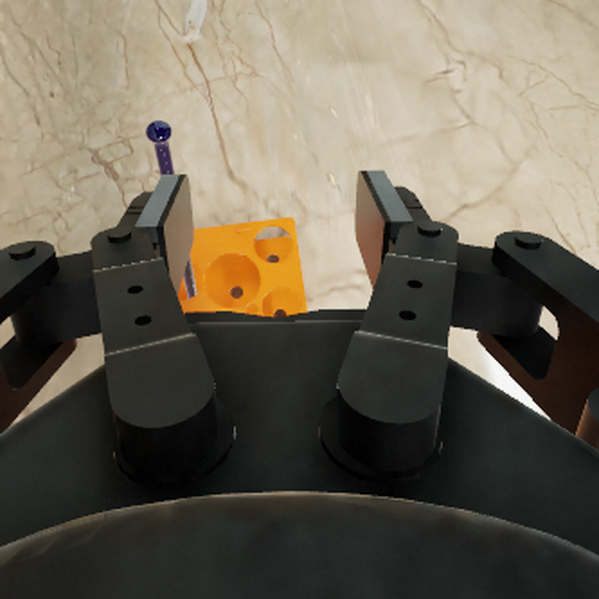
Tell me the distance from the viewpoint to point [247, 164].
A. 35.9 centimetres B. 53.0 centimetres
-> A
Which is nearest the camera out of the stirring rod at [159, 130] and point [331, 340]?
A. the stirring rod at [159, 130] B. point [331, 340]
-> B
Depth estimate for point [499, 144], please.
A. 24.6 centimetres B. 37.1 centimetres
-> B
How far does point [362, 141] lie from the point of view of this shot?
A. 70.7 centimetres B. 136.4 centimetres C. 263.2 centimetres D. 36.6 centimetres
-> D
